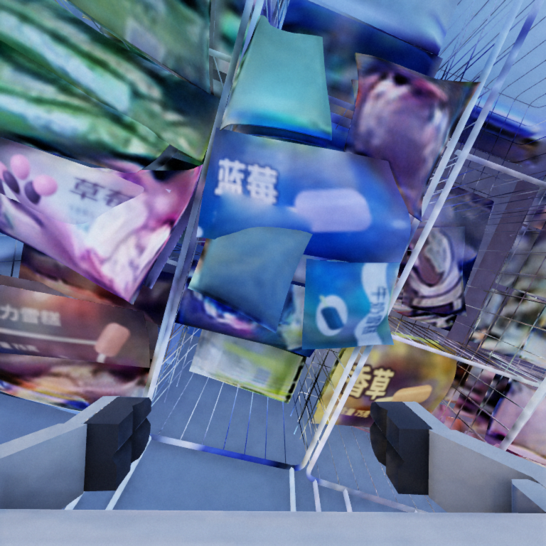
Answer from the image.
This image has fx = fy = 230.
Next, the distance between the point at 120,451 and the point at 349,142.
[a] 329 mm
[b] 553 mm
[c] 196 mm
[d] 929 mm
=> [c] 196 mm
Report the depth value at the point at 349,142.
[a] 264 mm
[b] 158 mm
=> [b] 158 mm
Say which is nearer to the lens: the point at 244,231 or the point at 318,10.
[a] the point at 244,231
[b] the point at 318,10
=> [a] the point at 244,231
The chocolate ice cream packet at pixel 122,328 is it farther from camera than the point at 374,357?
[a] No
[b] Yes
=> [a] No
For my depth test, please say which of the point at 120,451 and the wire freezer basket at pixel 505,71 is the farther object.
[a] the wire freezer basket at pixel 505,71
[b] the point at 120,451
=> [a] the wire freezer basket at pixel 505,71
Estimate the distance between the camera and the point at 241,161.
[a] 287 mm
[b] 160 mm
=> [b] 160 mm
How far is the point at 368,435 from where the picture was taken?
[a] 551 mm
[b] 382 mm
=> [b] 382 mm
